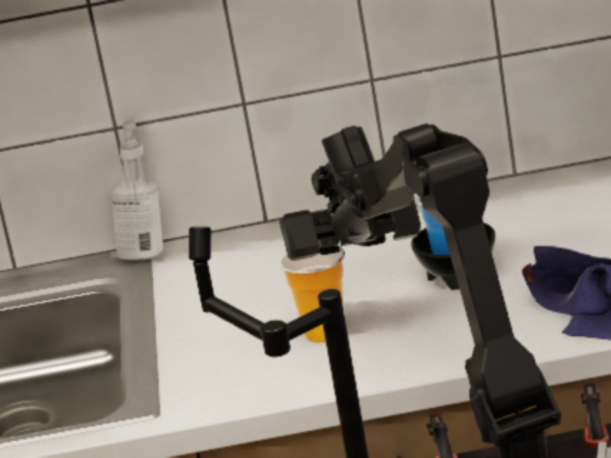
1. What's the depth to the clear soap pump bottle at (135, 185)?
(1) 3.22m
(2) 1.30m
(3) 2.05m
(1) 3.22m
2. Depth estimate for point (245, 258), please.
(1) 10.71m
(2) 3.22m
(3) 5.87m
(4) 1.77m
(2) 3.22m
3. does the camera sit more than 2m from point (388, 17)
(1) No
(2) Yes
(2) Yes
